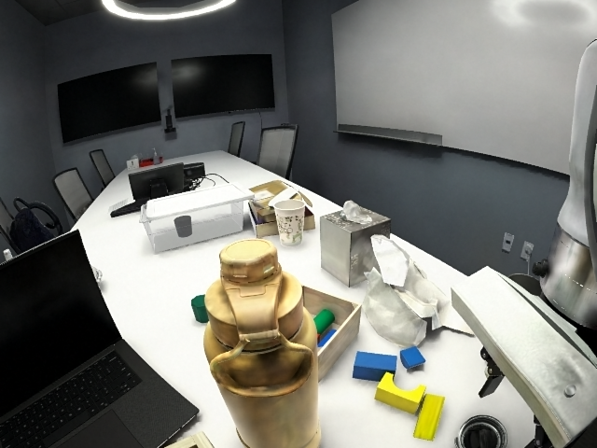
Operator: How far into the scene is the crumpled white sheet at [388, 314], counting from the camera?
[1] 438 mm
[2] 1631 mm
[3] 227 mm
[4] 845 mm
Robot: [1] 438 mm
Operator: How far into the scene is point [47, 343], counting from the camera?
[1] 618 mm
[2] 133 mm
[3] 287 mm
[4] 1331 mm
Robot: [3] 287 mm
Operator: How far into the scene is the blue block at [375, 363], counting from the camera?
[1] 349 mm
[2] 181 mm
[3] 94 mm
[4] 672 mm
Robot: [1] 349 mm
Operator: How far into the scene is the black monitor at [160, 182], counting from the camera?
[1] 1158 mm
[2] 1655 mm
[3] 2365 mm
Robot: [1] 1158 mm
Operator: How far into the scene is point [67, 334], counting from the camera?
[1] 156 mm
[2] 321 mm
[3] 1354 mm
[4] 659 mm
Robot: [2] 321 mm
